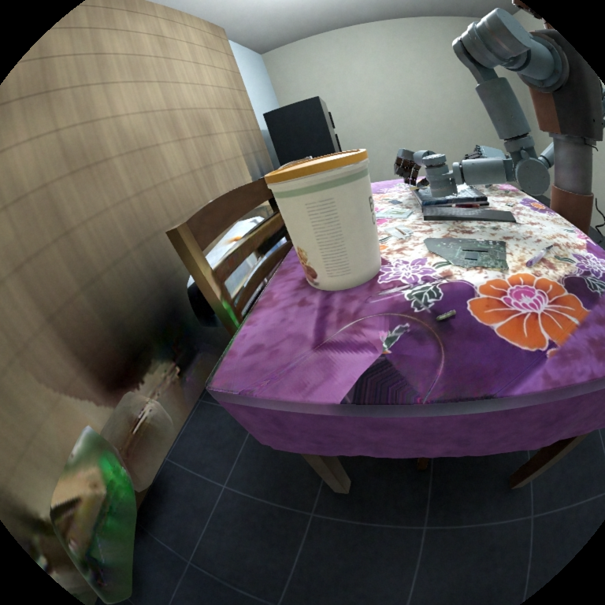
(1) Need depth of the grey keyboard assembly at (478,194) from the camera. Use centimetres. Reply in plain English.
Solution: The range from the camera to the grey keyboard assembly at (478,194) is 61.6 centimeters.
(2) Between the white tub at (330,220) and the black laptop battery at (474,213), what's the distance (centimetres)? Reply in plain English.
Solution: The 3D distance between the white tub at (330,220) and the black laptop battery at (474,213) comes to 45.7 centimeters.
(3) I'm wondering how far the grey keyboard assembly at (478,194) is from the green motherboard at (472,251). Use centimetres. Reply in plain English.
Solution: In the real scene, the green motherboard at (472,251) and the grey keyboard assembly at (478,194) are separated by 37.3 centimeters, point to point.
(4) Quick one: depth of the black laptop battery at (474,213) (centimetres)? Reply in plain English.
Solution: The range from the camera to the black laptop battery at (474,213) is 54.1 centimeters.
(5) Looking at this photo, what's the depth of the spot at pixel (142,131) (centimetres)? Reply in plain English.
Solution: Looking through the camera, the spot at pixel (142,131) is about 101.3 centimeters away.
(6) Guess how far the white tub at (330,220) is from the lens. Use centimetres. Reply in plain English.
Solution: The white tub at (330,220) is at a depth of 37.2 centimeters.
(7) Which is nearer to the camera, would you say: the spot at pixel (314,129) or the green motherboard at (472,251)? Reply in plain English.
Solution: Between the spot at pixel (314,129) and the green motherboard at (472,251), the one that comes first in depth is the green motherboard at (472,251).
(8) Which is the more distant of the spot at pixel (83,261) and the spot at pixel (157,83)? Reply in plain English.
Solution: Of the spot at pixel (83,261) and the spot at pixel (157,83), the one farther from the camera is the spot at pixel (157,83).
